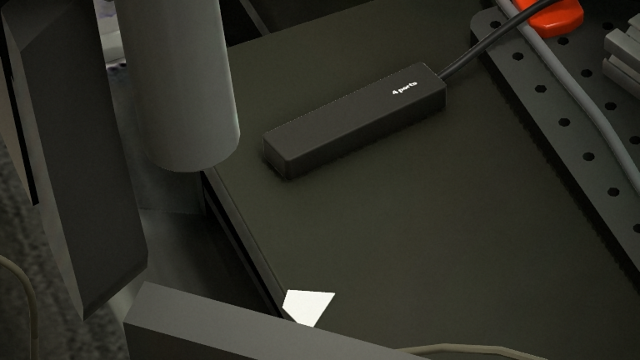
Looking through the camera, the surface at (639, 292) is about 1.078 metres away.
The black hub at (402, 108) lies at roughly 1.144 metres from the camera.
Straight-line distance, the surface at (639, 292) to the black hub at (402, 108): 0.153 metres.
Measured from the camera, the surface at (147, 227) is 2.307 metres away.
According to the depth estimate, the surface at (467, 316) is 1.073 metres from the camera.
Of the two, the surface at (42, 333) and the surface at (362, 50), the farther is the surface at (42, 333).
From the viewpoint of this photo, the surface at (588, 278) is 1.085 metres away.
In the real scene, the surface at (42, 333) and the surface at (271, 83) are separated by 1.088 metres, point to point.
